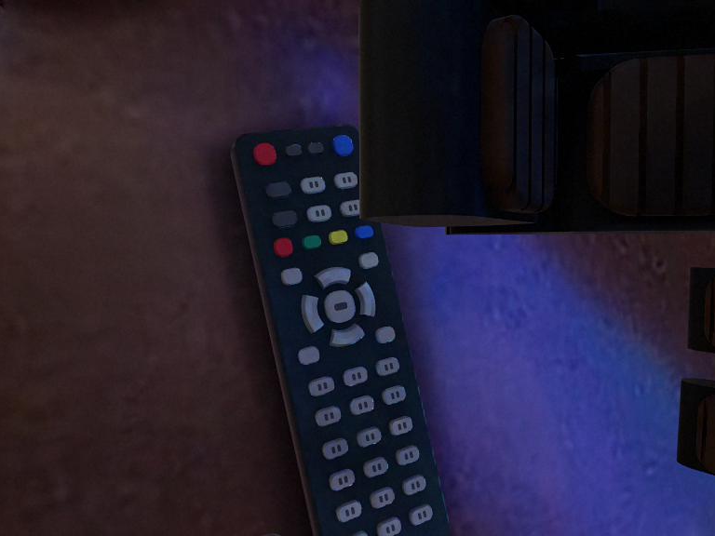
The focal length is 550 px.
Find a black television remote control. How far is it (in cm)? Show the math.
Position in the image: (335, 431)
Edge pixels: (272, 351), (403, 322)
Size in the image = √((403 - 272)² + (351 - 322)²) = 134 px
True size ≈ 4.6 cm
Depth = focal length × true size / size in the image = 550 × 4.6 / 134 = 18.9 cm
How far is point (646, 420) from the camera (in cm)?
25.1
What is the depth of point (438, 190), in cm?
4.6
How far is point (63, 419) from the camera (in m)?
0.163
